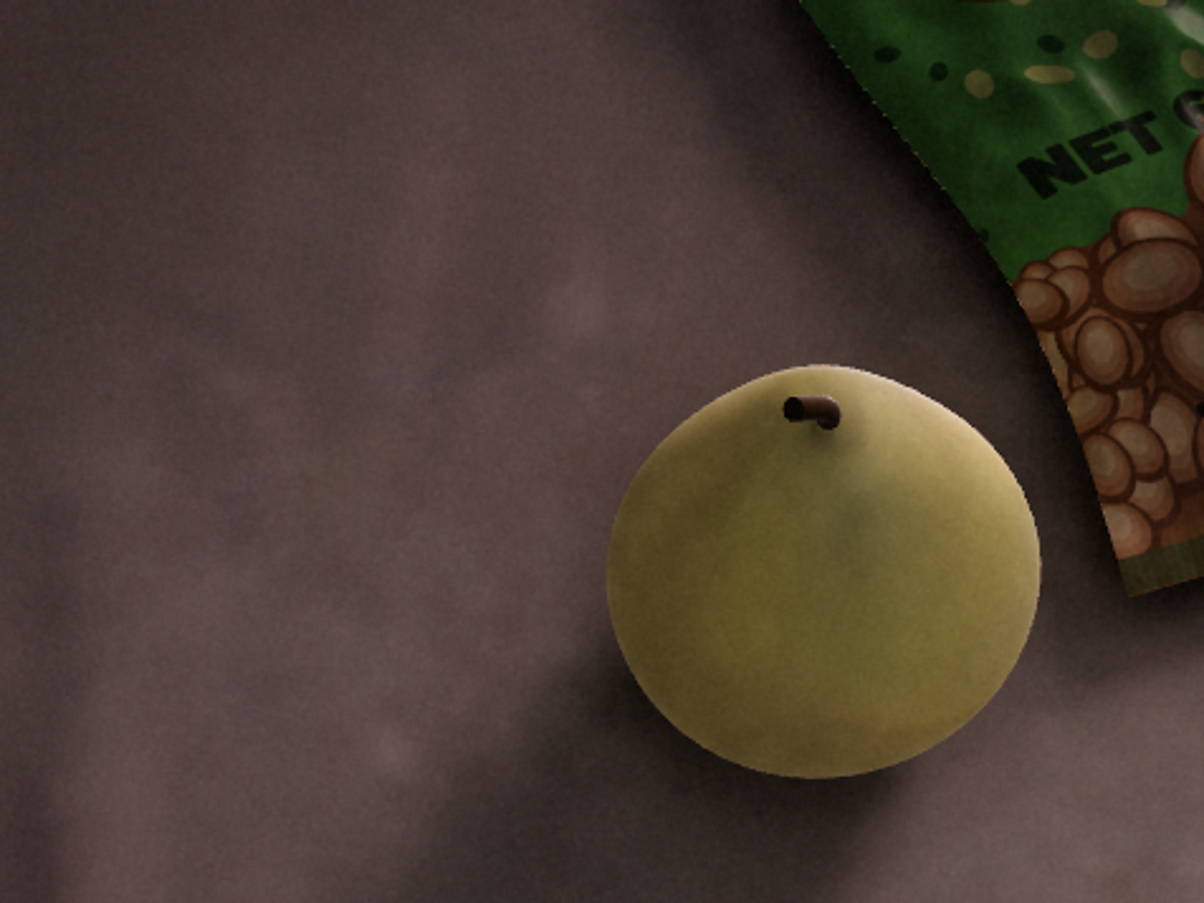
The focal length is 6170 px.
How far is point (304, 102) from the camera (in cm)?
113.5
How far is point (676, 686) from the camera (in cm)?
104.3
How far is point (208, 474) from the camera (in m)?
1.098
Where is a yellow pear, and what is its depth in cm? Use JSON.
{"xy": [861, 598], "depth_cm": 102.9}
